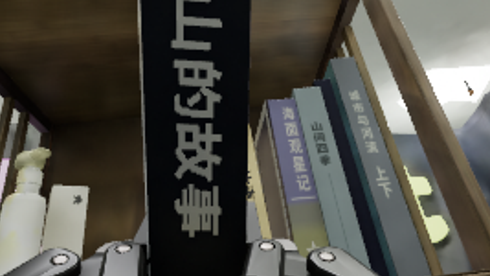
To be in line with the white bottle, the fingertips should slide twenty-one centimetres to the left.
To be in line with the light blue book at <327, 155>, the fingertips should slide thirteen centimetres to the right.
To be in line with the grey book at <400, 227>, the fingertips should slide nineteen centimetres to the right.
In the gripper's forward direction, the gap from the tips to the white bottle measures nineteen centimetres.
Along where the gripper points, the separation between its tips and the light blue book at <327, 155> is twenty-five centimetres.
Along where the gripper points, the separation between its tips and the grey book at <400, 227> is nineteen centimetres.
